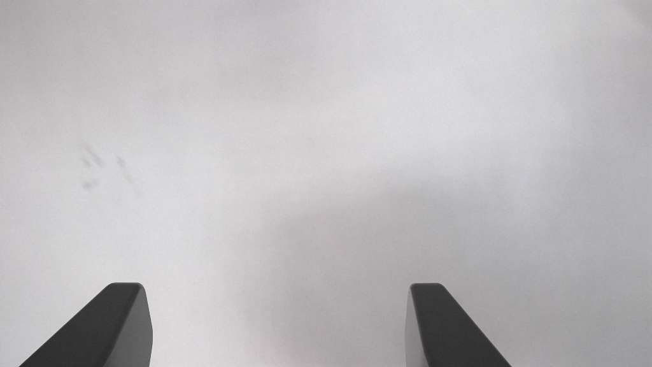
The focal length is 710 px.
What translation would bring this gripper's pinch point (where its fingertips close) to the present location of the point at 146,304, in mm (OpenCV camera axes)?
(-17, -1, -3)

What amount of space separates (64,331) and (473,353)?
45 mm

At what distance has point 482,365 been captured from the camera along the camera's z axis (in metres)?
0.073

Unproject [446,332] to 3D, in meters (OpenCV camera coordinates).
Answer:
(0.013, 0.016, 0.078)

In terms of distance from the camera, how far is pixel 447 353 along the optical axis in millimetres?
75

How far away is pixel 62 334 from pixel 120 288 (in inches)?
0.41

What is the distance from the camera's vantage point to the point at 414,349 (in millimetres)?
84

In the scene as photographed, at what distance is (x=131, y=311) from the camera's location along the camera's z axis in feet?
0.274

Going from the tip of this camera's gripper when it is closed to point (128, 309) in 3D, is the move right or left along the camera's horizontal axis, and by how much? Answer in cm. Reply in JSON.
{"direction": "left", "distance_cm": 1.7}

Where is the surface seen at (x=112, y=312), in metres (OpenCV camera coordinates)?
(-0.025, 0.015, 0.082)

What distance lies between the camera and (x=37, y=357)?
0.074 meters

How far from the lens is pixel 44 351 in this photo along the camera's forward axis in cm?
7.5

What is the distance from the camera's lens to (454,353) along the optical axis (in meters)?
0.075

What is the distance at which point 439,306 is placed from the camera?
3.27 inches

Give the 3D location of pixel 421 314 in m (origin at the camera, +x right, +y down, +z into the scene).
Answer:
(0.011, 0.015, 0.081)

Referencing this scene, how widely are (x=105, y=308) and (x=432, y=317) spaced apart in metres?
0.038

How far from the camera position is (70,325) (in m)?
0.079

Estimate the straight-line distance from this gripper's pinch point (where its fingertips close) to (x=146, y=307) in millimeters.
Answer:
17
